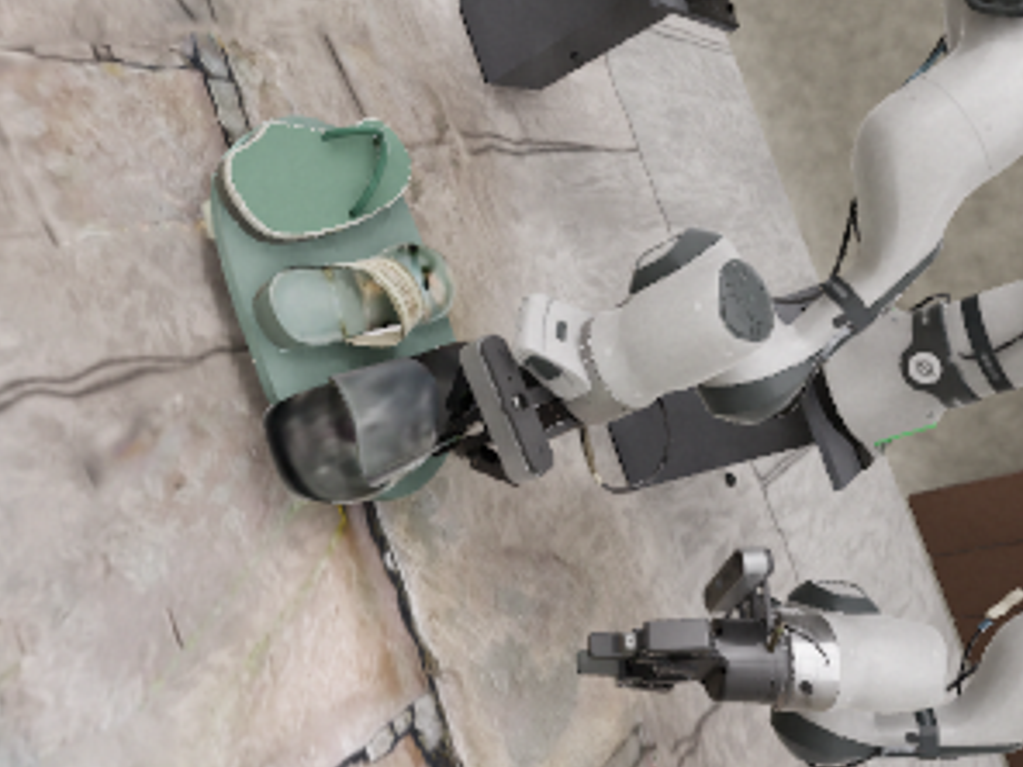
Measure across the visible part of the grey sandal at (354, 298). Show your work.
Physical size ≈ 8.3 cm
Endpoints: (347, 263), (364, 345)
Apparent size = √((364 − 347)² + (345 − 263)²) = 84 px
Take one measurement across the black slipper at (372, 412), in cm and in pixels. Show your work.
Physical size ≈ 11.5 cm
Endpoints: (361, 369), (393, 486)
Apparent size = √((393 − 361)² + (486 − 369)²) = 121 px
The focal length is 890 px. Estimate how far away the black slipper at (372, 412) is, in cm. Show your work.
Distance = focal length × physical size ÷ apparent size = 890 × 11.5 ÷ 121 = 84.6 cm
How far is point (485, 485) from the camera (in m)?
1.019
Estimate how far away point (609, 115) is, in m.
1.574
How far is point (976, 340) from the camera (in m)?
0.951
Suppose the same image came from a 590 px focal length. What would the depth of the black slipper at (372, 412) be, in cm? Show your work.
Distance = focal length × physical size ÷ apparent size = 590 × 11.5 ÷ 121 = 56.1 cm
